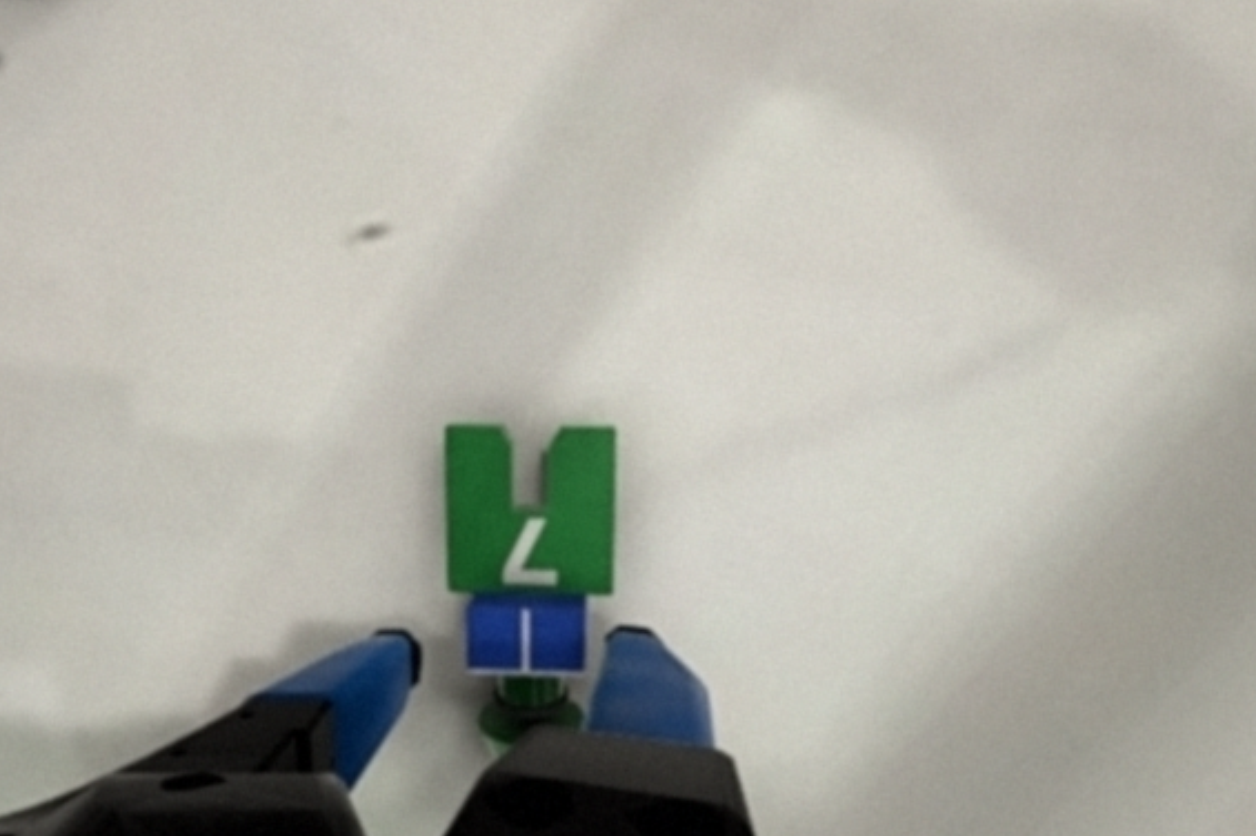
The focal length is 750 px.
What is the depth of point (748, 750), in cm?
16.2
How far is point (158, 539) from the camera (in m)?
0.160
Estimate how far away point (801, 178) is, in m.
0.143
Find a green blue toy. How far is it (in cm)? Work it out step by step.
Location: (570, 541)
Opposite edges: (446, 590), (613, 590)
Size in the image = 613 - 446 = 167 px
True size ≈ 3.2 cm
Distance = focal length · true size / size in the image = 750 · 3.2 / 167 = 14.4 cm
